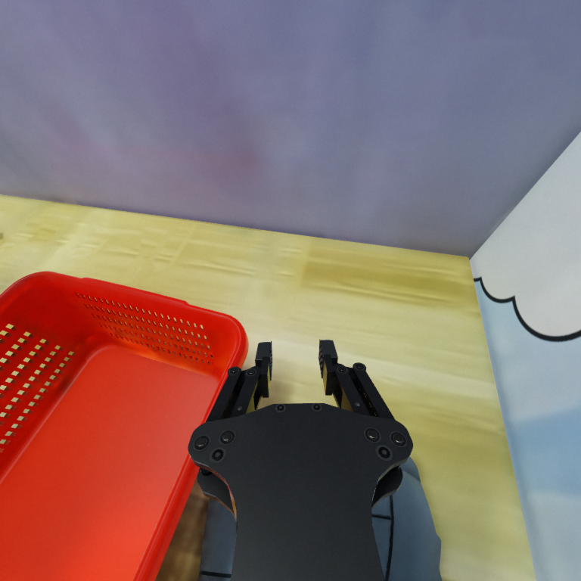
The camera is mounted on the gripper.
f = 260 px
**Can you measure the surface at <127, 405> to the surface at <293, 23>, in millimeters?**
Best guess: 414 millimeters.

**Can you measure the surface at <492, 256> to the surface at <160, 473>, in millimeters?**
Best guess: 455 millimeters.

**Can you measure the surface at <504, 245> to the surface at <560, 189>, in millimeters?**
Best guess: 82 millimeters.

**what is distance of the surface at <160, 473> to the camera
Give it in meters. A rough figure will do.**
0.26 meters, roughly.

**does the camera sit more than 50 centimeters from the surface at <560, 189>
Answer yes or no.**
no

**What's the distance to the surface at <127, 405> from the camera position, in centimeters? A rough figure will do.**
The surface at <127, 405> sits about 29 centimeters away.

